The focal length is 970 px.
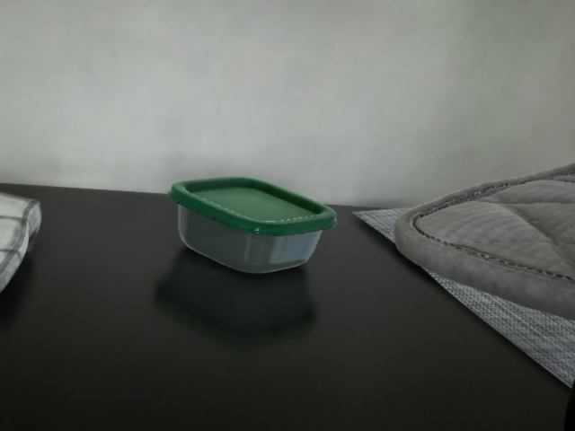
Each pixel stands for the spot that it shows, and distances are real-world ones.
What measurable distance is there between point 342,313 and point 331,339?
0.136 feet

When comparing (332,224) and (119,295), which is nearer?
(119,295)

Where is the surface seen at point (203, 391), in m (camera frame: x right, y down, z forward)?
(-0.037, 0.077, 0.422)

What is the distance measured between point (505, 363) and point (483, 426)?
85mm

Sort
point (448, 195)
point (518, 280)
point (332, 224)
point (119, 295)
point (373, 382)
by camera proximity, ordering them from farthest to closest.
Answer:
point (332, 224) > point (119, 295) > point (373, 382) > point (448, 195) > point (518, 280)

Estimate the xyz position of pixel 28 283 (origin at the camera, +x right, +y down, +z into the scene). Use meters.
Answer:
(-0.133, 0.035, 0.498)

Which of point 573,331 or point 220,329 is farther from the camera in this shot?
point 573,331

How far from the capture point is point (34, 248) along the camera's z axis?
548 mm

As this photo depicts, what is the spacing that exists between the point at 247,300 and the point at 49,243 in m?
0.122

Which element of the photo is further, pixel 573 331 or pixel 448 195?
pixel 573 331

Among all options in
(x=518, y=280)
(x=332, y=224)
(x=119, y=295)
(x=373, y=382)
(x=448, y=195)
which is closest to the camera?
(x=518, y=280)

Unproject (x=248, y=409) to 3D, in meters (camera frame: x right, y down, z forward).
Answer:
(-0.017, 0.083, 0.414)

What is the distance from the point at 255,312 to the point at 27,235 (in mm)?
126

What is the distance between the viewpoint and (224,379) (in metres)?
0.437

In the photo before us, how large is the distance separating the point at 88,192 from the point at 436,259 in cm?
41.1

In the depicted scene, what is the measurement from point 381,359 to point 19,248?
19.1 centimetres

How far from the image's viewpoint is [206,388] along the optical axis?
0.426 metres

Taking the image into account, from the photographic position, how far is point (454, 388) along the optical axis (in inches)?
18.83

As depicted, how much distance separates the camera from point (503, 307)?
0.607 metres

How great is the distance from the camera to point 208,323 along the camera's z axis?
495 millimetres

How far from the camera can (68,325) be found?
1.507 ft

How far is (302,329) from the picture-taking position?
511mm

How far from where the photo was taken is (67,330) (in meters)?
0.453
